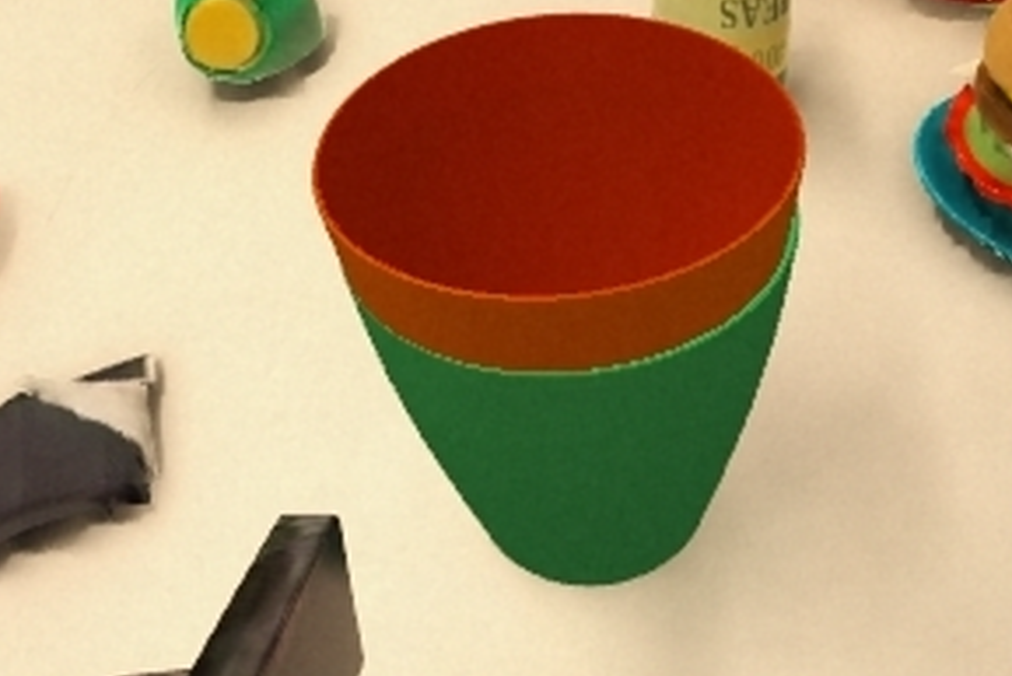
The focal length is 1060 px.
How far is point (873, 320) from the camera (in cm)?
26.8
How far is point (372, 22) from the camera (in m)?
0.375
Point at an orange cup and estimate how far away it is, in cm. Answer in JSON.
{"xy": [611, 173], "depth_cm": 20.8}
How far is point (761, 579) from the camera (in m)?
0.219
